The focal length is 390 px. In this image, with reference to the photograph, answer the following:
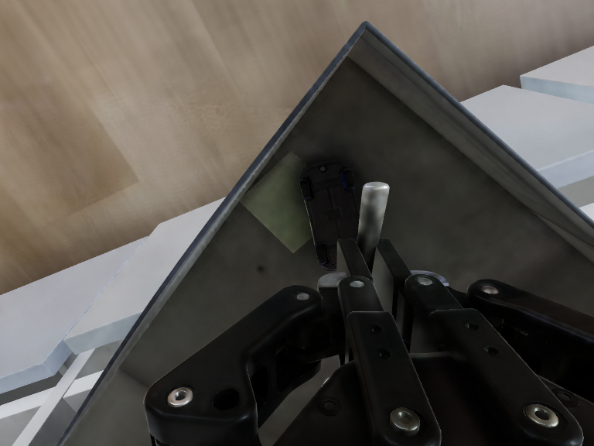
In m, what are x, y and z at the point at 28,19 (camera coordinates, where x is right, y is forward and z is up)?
(-0.400, 0.580, 0.302)

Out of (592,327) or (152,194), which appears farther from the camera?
(152,194)

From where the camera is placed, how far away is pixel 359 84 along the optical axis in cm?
23.7

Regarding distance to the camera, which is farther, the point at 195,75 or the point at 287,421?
the point at 195,75

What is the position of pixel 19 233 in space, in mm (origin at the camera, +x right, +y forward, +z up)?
(-520, 731, -20)

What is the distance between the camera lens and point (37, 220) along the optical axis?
71.9 cm

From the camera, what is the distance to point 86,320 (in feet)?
1.226

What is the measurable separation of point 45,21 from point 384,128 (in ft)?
1.956

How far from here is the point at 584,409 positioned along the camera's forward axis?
8.0 centimetres

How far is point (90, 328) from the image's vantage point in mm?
354

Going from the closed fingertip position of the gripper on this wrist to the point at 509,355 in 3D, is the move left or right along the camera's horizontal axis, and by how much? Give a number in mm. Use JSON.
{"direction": "right", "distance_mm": 18}

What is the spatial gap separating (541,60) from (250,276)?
1.894 feet

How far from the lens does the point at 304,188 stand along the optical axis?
24.1 centimetres

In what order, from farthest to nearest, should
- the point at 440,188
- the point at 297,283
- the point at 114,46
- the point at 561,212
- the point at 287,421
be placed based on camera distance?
the point at 114,46 → the point at 287,421 → the point at 297,283 → the point at 440,188 → the point at 561,212

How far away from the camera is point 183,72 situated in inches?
23.85

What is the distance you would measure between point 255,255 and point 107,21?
1.658 feet

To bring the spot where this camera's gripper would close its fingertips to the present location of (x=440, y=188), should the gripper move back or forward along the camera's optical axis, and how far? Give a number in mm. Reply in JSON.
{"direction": "forward", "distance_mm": 85}

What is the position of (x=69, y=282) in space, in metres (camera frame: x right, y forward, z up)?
(-0.319, 0.547, -0.083)

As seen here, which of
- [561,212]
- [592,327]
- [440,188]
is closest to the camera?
[592,327]

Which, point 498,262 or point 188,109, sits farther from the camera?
point 188,109

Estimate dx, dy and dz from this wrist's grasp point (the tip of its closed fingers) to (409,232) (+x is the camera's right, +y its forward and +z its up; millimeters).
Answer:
(48, 96, 9)

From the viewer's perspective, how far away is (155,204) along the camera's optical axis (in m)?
0.700

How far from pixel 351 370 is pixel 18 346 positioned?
0.460 meters

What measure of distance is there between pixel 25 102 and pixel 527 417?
0.774 metres

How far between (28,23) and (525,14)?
73.2cm

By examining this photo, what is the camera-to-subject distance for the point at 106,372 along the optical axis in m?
0.180

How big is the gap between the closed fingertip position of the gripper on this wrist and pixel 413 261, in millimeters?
117
